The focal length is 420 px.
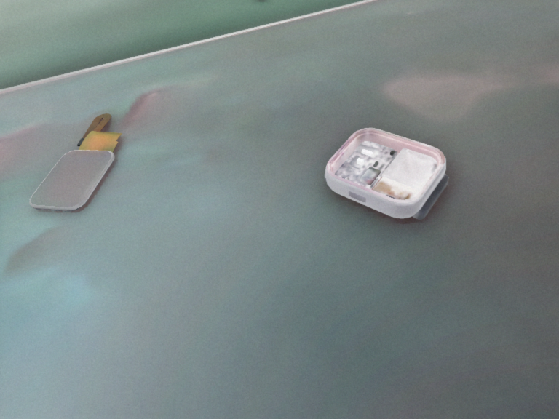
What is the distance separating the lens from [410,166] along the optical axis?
0.185 m

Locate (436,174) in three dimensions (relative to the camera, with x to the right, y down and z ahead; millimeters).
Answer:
(64, -15, 174)

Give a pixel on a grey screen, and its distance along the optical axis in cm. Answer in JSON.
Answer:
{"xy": [76, 166], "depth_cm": 23.8}

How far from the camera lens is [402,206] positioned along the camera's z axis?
0.168m

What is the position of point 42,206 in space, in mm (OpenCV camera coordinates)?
(-124, -2, 221)

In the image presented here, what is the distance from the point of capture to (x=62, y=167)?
0.240 meters

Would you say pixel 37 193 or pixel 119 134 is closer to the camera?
pixel 37 193

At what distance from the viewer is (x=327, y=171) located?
0.187 metres

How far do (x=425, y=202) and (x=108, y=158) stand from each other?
170 millimetres

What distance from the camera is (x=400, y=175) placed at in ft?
0.597

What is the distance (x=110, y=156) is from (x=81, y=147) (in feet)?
0.081

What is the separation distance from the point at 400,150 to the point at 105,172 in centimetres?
15.6

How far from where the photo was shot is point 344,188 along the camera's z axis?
0.598ft

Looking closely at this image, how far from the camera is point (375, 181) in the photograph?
0.607 feet

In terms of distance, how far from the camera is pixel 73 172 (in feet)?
0.771

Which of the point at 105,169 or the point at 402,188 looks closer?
the point at 402,188

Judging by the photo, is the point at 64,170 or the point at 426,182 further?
the point at 64,170
